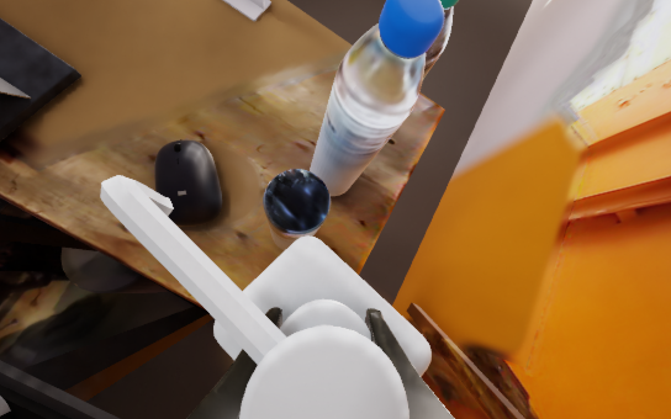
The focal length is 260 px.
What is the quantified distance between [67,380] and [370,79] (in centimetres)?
40.2

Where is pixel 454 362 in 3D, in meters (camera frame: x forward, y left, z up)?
(0.777, -0.369, -0.477)

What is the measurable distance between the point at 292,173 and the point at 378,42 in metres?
0.088

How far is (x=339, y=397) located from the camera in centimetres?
4.2

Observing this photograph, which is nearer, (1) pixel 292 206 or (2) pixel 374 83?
(2) pixel 374 83

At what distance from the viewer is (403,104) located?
0.153 m

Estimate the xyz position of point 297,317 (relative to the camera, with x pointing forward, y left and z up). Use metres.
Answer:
(0.083, 0.012, -0.035)

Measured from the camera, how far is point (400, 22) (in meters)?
0.117

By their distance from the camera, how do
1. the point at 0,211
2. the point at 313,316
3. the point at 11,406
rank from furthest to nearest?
the point at 0,211
the point at 11,406
the point at 313,316

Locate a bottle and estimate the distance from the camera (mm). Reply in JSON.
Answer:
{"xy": [380, 81], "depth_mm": 141}

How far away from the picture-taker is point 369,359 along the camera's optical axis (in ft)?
0.144

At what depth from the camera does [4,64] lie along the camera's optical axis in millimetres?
274

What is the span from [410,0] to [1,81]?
385 mm

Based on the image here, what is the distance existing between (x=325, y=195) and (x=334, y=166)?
2.63 inches

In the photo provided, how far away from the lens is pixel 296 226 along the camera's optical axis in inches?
6.58

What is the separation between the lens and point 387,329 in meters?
0.082

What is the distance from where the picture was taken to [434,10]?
120mm

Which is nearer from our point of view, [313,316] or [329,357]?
[329,357]
